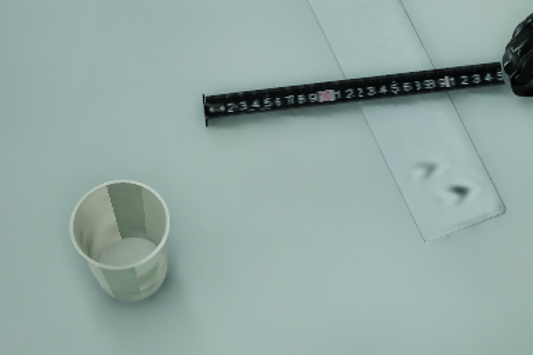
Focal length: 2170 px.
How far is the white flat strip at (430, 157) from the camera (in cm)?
177.1
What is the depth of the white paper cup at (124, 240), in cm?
160.5
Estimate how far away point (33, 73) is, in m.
1.763
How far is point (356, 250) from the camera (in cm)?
168.9
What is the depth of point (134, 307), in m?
1.664
